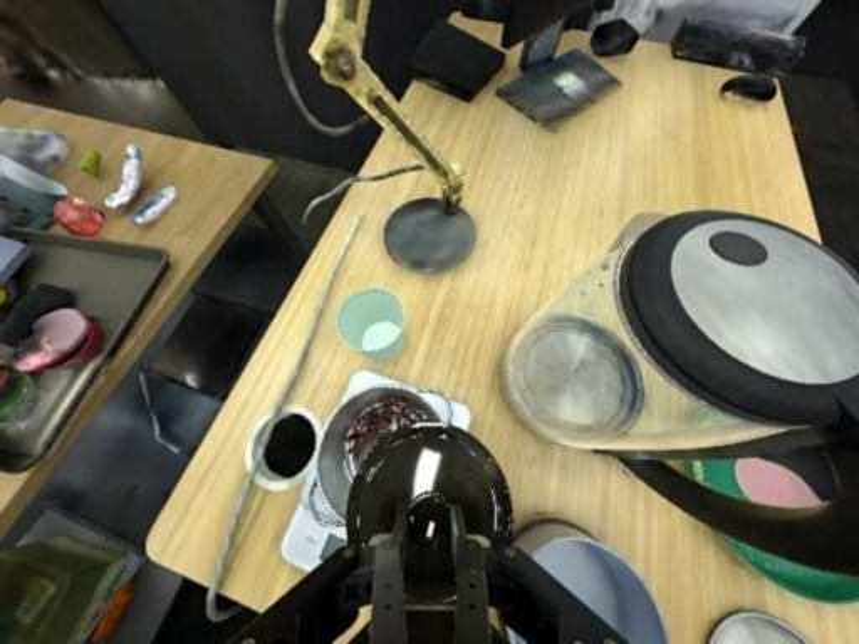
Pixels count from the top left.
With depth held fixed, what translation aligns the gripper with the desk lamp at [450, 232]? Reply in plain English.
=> 3.3 cm to the right and 30.1 cm up should do it.
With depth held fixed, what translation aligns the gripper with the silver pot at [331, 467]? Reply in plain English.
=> 9.6 cm to the left and 0.1 cm up should do it.
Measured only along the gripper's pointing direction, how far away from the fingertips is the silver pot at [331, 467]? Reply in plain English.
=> Approximately 8.7 cm.
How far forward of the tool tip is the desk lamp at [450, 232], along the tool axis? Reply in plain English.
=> Roughly 20.6 cm ahead of the tips.
